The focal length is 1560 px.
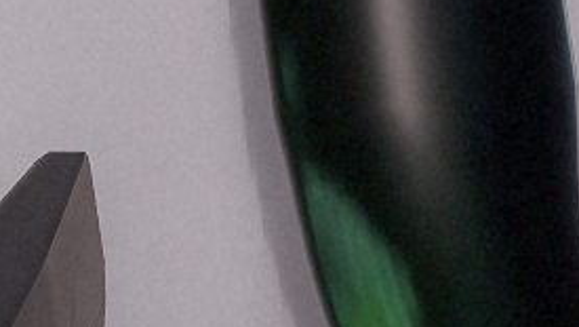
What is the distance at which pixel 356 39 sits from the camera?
0.133 m

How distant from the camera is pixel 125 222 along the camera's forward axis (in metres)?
0.149

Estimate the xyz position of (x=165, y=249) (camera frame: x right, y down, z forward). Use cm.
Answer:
(-1.2, 0.8, 14.9)

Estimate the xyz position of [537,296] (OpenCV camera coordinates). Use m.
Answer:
(0.022, 0.012, 0.136)

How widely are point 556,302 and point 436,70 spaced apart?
0.023 metres

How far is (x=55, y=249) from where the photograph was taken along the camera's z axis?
9.6cm

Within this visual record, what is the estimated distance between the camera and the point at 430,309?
0.134m

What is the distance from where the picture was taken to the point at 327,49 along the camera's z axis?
13.3 cm

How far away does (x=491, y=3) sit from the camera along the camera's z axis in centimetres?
13.6

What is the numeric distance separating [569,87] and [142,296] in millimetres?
45

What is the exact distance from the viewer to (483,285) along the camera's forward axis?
5.28 inches

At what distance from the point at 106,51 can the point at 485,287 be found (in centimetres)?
4.3

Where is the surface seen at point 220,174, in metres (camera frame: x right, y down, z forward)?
(-0.007, 0.001, 0.149)

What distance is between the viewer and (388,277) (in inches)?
5.26

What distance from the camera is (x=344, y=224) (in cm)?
13.4
